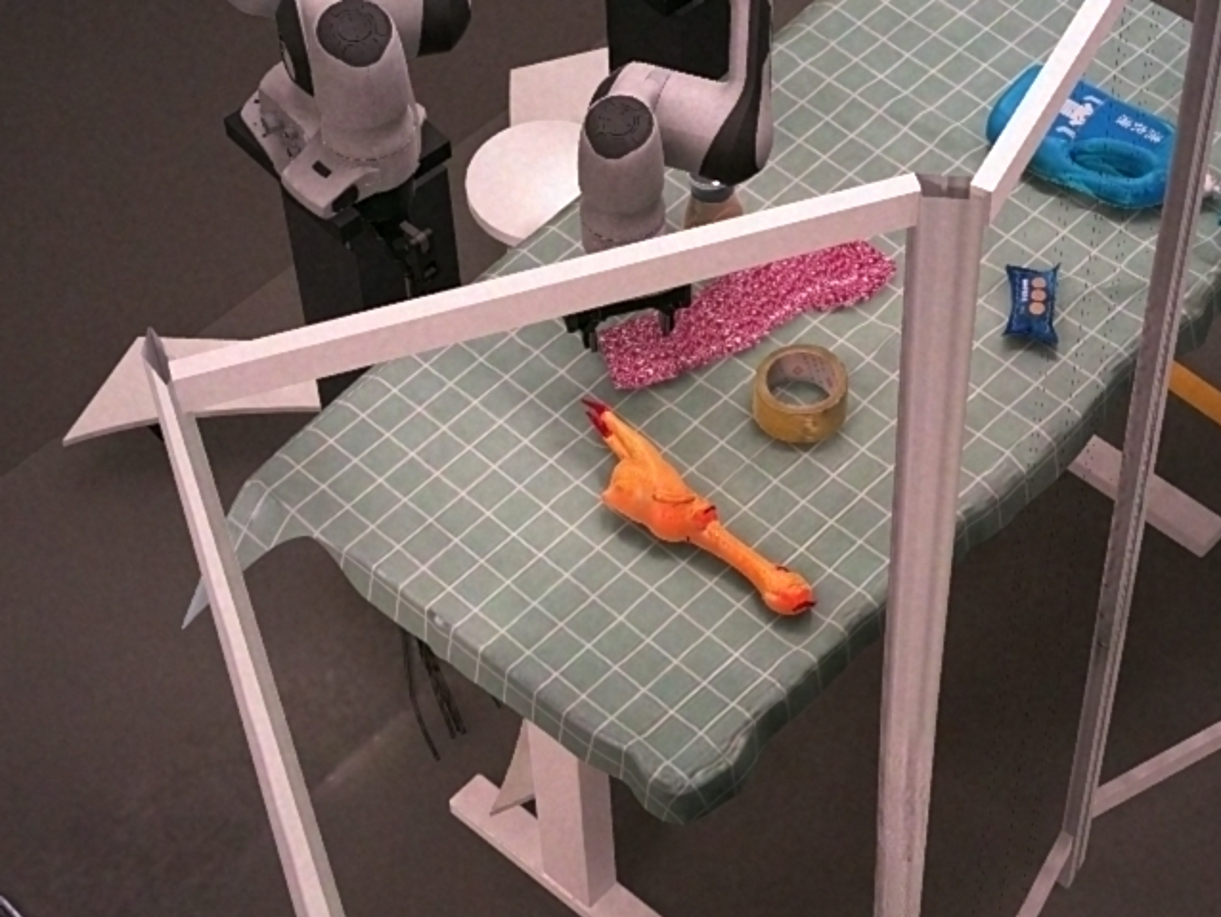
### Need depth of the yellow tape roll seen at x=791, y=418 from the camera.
3.13 meters

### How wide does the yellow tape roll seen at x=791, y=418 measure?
0.10 meters

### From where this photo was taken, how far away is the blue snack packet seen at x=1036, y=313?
3.23 meters

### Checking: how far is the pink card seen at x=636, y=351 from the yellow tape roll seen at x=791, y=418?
0.21 meters

